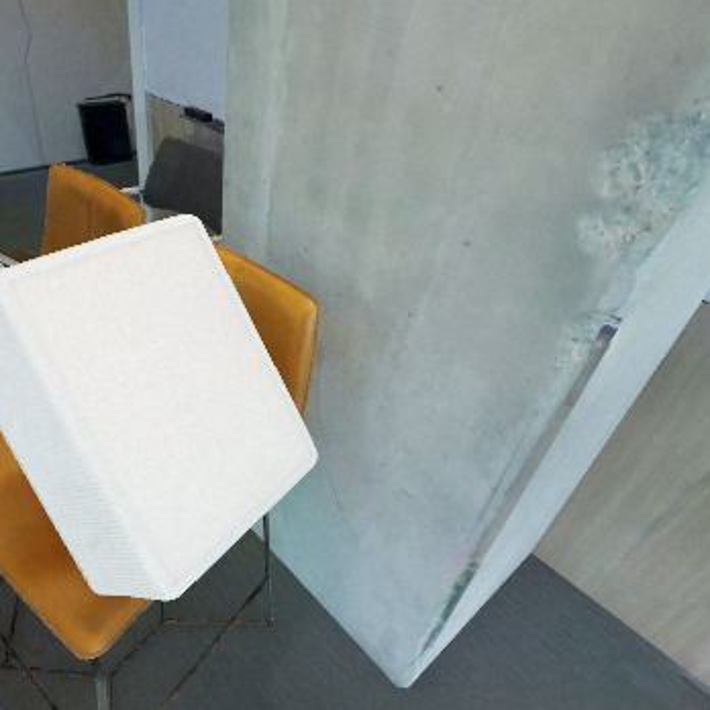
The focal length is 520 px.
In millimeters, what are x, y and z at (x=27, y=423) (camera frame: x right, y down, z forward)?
(-333, 72, 473)

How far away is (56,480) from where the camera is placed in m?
0.49

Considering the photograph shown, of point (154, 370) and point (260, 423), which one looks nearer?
point (154, 370)

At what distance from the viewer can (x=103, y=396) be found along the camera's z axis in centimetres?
46.6

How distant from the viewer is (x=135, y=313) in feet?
1.69

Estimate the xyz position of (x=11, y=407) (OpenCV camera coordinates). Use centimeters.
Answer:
(-35.7, 5.6, 47.9)

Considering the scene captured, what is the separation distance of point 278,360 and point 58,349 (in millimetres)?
404

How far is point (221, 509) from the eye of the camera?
1.792ft

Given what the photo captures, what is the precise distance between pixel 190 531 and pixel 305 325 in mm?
357

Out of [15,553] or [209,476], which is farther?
[15,553]

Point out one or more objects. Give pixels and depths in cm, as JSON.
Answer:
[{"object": "white storage box", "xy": [143, 333], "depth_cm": 51.7}]

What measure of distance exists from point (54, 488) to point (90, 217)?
710 millimetres

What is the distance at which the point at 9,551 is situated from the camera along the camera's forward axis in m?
0.63

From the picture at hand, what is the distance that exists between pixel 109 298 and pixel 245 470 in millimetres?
246

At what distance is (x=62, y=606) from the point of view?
582mm

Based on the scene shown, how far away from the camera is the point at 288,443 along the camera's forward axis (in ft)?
2.13

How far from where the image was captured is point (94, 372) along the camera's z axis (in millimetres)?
465

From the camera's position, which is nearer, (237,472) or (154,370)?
(154,370)
